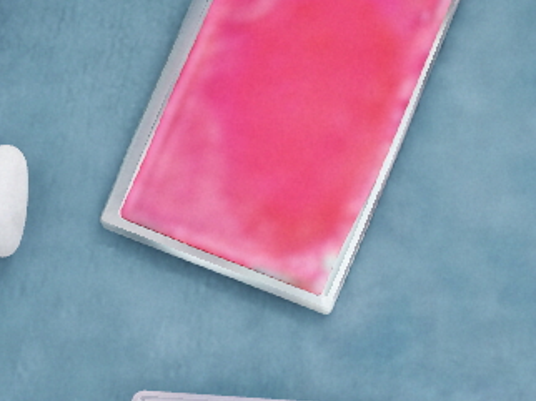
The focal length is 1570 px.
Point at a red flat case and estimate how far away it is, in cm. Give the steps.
Location: (273, 17)
Opposite edges: (171, 45), (402, 140)
Span in the image = √((402 - 171)² + (140 - 45)²) = 250 px
Physical span ≈ 7.8 cm
Distance = focal length × physical span / span in the image = 1570 × 7.8 / 250 = 49.0 cm
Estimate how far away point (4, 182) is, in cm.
47.4
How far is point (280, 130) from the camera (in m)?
0.489
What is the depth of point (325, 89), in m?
0.490
